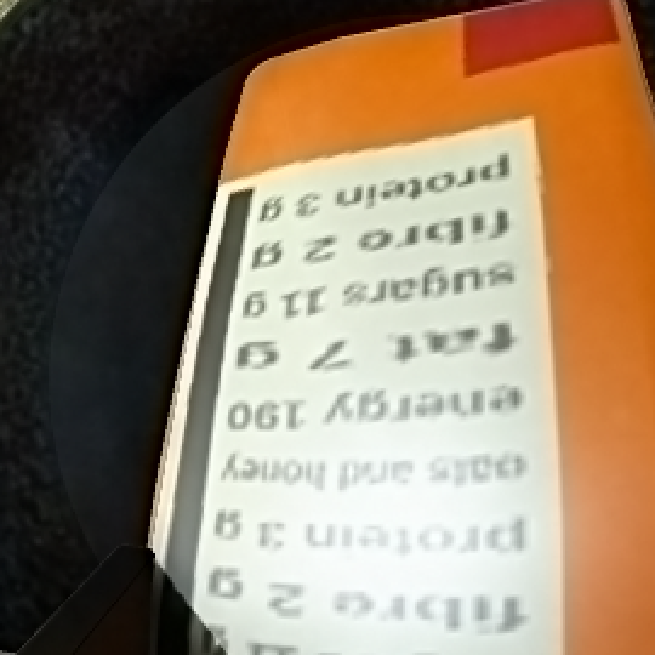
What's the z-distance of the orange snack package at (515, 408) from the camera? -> around 68 mm
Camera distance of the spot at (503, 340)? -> around 71 mm
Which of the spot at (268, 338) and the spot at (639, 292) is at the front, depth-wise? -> the spot at (639, 292)
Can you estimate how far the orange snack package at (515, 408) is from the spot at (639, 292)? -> around 19 mm
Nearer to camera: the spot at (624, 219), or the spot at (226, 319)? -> the spot at (624, 219)
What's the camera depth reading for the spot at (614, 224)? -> around 69 mm
